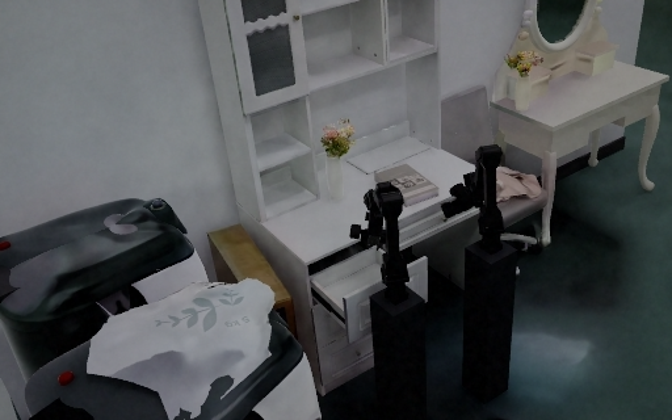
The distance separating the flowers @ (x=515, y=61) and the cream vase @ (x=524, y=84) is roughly 0.14 meters.
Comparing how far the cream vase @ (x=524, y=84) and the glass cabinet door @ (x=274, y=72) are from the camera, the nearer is the glass cabinet door.
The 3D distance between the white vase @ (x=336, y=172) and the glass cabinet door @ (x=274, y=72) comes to 0.54 meters.
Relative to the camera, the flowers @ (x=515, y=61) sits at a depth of 3.51 meters.
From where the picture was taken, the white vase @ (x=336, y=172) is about 2.93 meters away.
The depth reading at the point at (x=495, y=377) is 2.89 meters.
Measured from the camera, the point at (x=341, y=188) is 2.98 meters away.
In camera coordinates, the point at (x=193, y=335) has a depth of 1.81 meters.
